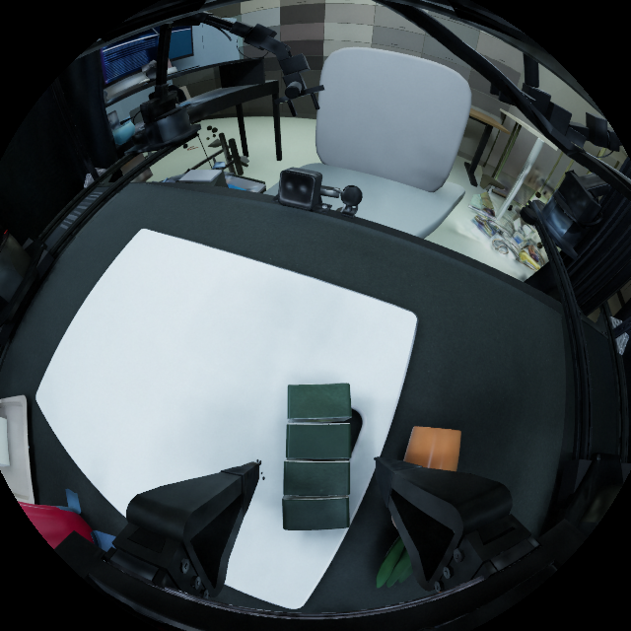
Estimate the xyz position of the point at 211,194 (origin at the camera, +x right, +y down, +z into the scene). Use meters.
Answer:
(-0.153, -0.177, 0.302)

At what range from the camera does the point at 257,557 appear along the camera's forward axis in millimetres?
106

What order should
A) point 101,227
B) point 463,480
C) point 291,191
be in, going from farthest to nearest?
point 101,227 → point 291,191 → point 463,480

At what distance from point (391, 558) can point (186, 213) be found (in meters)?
0.424

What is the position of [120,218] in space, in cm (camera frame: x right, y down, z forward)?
(-32.9, -16.4, 29.3)

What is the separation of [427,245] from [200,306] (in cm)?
25.8

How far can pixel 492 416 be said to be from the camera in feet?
0.537

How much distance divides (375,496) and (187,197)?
428mm

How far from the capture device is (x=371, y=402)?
0.168m

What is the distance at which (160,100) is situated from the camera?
32.7 centimetres

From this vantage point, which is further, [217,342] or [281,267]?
[281,267]

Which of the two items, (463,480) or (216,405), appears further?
(216,405)

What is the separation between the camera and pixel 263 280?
219 millimetres

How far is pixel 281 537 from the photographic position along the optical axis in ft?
0.381

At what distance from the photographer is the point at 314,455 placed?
0.118m

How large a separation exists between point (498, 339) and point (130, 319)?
1.238ft

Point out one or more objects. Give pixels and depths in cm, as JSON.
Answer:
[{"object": "sushi slice", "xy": [331, 409], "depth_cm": 13.1}]

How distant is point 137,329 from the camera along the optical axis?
0.190 meters
